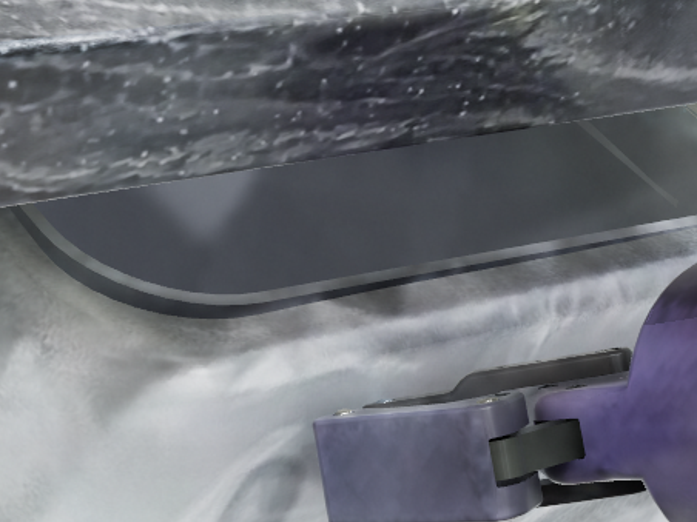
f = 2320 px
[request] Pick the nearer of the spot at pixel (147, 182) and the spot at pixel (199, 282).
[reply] The spot at pixel (147, 182).
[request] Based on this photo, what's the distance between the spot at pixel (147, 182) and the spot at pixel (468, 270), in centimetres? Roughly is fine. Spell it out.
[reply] Sixteen centimetres.
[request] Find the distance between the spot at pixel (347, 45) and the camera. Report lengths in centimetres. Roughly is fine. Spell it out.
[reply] Forty-nine centimetres.
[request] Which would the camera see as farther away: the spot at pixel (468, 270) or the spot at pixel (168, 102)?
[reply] The spot at pixel (468, 270).
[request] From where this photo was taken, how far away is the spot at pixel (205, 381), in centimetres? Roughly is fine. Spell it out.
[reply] Fifty-five centimetres.
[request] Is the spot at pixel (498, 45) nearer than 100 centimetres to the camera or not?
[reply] Yes.
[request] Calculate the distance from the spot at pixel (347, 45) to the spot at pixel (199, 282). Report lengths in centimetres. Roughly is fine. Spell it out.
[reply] Forty-six centimetres.
